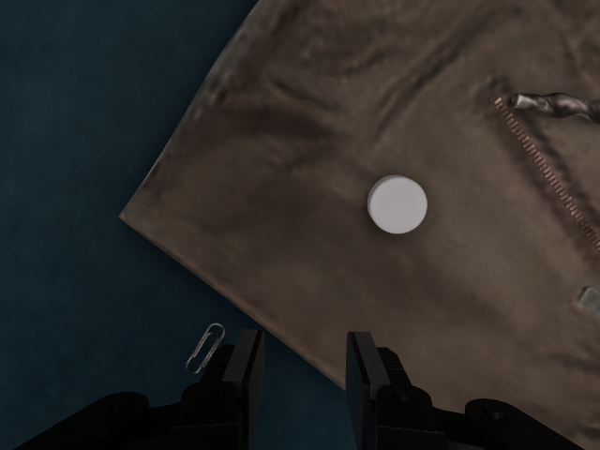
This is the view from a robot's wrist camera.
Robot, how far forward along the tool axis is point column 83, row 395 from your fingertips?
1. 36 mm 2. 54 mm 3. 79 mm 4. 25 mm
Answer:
3.
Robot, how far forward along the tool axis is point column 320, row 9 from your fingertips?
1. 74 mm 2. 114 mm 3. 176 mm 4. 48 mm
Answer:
4.
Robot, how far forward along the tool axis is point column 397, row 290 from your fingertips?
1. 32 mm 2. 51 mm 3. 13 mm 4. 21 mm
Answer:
2.
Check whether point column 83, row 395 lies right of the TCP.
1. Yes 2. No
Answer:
2.
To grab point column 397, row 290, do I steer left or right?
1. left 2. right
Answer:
2.
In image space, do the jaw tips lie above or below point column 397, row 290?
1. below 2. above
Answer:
1.
